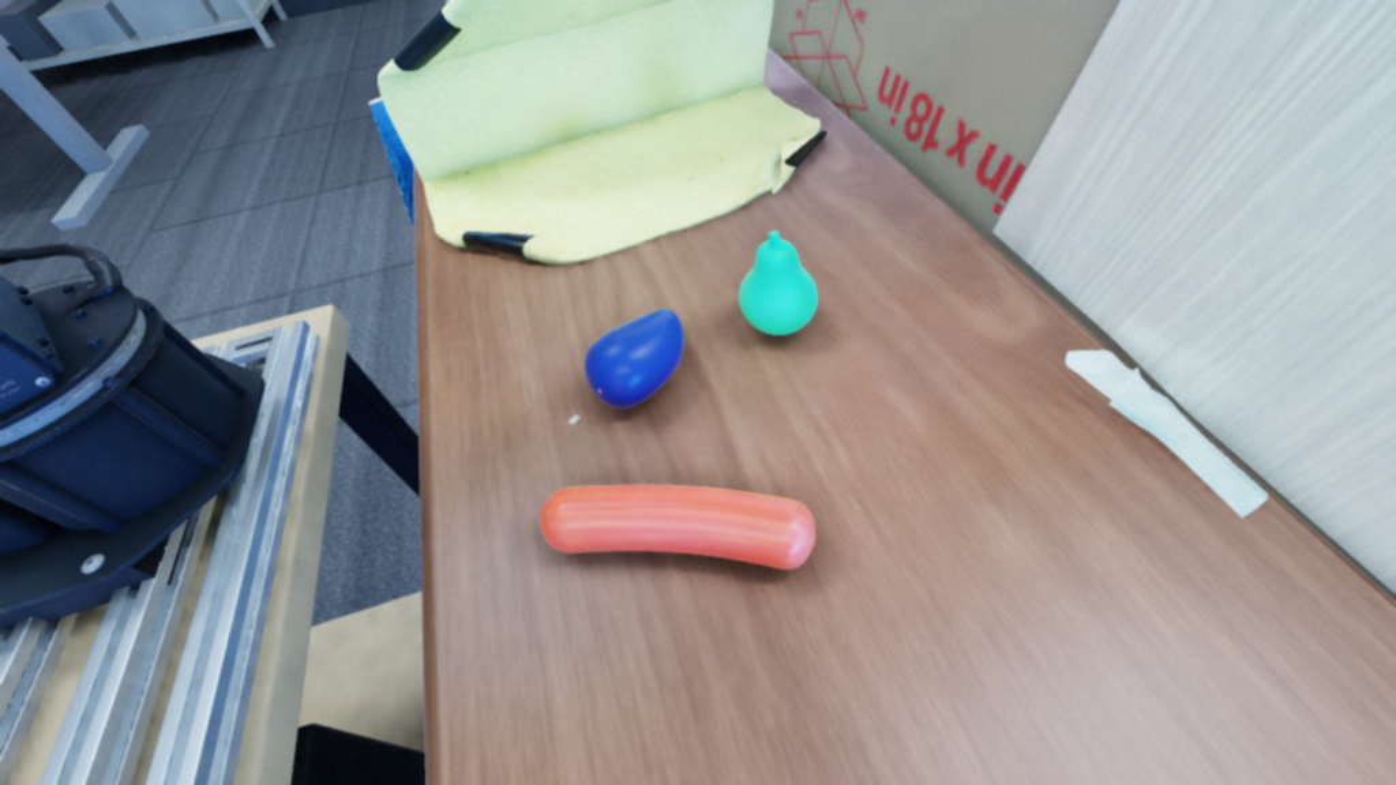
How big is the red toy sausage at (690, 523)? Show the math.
Physical span: about 10.7 cm
Edges: (541, 512), (814, 533)
Span in pixels = sqrt((814 - 541)^2 + (533 - 512)^2) = 274 px
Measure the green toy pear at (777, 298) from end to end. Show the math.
Physical span: about 4.2 cm
Edges: (762, 331), (797, 257)
Span in pixels = sqrt((797 - 762)^2 + (331 - 257)^2) = 82 px
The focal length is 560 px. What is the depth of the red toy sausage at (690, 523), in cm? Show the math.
Distance from the camera = focal length * physical span / span in pixels = 560 * 10.7 / 274 = 21.9 cm
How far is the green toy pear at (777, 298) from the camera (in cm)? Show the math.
Distance from the camera = focal length * physical span / span in pixels = 560 * 4.2 / 82 = 28.7 cm
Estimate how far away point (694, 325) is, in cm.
31.9
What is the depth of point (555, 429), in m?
0.281
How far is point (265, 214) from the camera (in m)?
1.699
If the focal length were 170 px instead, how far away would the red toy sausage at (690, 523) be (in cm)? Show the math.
Distance from the camera = focal length * physical span / span in pixels = 170 * 10.7 / 274 = 6.6 cm
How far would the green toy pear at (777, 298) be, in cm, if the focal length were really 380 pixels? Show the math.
Distance from the camera = focal length * physical span / span in pixels = 380 * 4.2 / 82 = 19.5 cm
